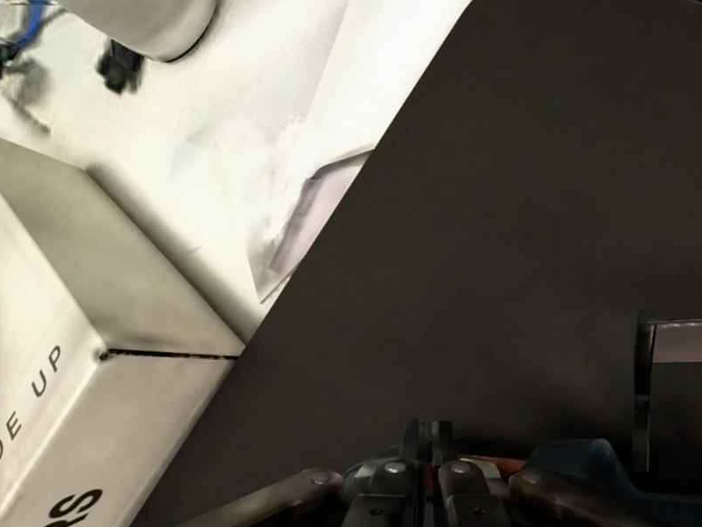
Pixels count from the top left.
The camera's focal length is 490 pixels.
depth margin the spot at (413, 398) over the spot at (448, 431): 11 centimeters
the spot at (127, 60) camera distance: 55 centimeters
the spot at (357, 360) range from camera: 29 centimeters
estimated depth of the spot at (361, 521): 10 centimeters
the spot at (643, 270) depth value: 22 centimeters
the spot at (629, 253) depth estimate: 22 centimeters
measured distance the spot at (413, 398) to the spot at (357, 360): 4 centimeters
